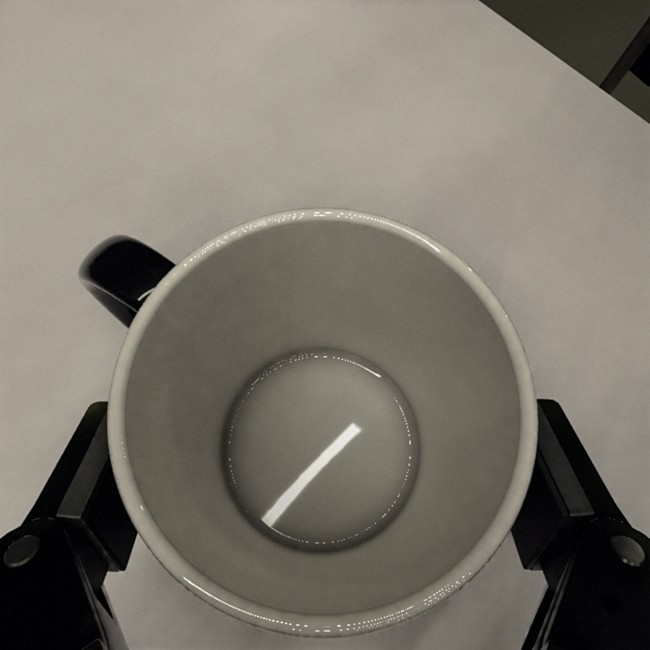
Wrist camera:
Depth of the point at column 518, row 389 from the viewer? Answer: 8.9 cm
Depth of the black mug at column 278, row 422 from the viewer? Answer: 17.4 cm
Depth of the point at column 87, row 344 from the viewer? Answer: 21.0 cm
Depth of the point at column 646, row 317 from the viewer? Answer: 22.0 cm
